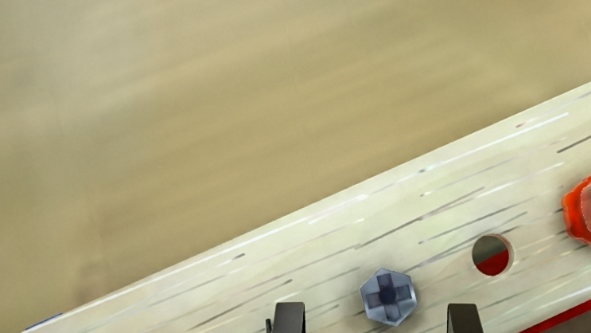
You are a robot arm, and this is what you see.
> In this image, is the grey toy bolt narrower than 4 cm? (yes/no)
Yes.
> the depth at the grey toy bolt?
Roughly 28.3 cm.
